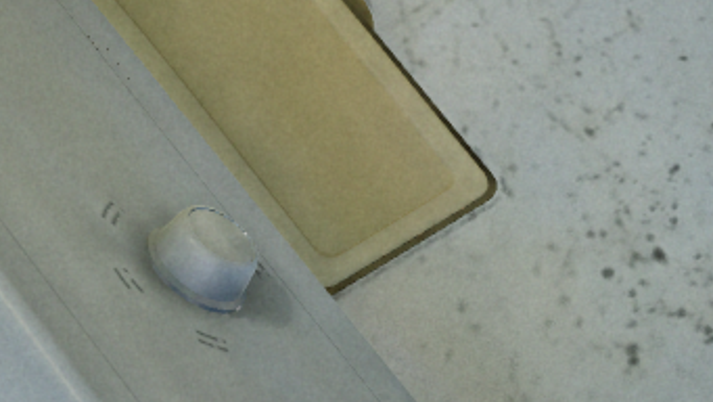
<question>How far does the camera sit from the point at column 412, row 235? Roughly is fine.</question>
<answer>Approximately 4 feet</answer>
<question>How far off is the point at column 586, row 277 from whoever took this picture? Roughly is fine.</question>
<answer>Approximately 4 feet</answer>
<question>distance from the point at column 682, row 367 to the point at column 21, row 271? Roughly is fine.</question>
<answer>Approximately 1 foot</answer>
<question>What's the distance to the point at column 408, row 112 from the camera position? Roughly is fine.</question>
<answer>Approximately 4 feet</answer>
